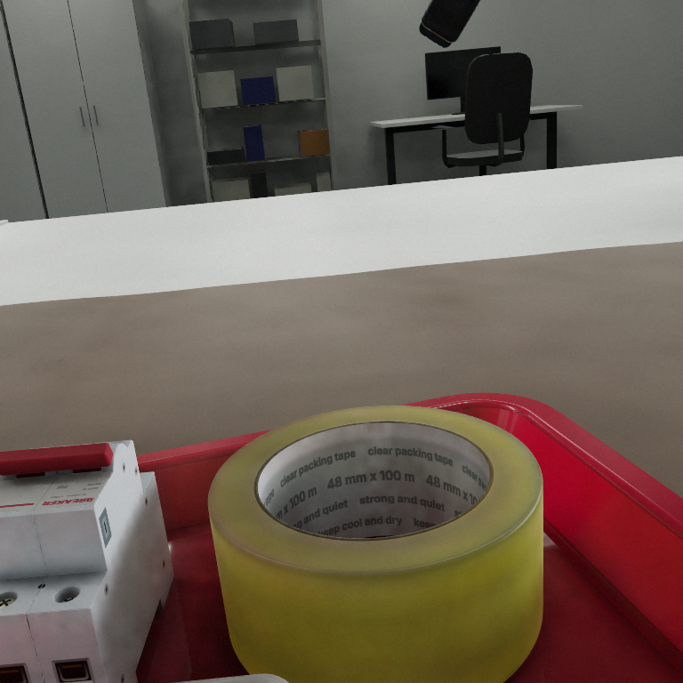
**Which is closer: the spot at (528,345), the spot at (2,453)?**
The spot at (2,453)

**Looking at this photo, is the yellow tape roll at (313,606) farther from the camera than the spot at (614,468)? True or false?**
False

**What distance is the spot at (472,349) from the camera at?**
508 millimeters

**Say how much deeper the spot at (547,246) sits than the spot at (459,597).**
613 millimeters

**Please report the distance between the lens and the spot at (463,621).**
201 millimeters

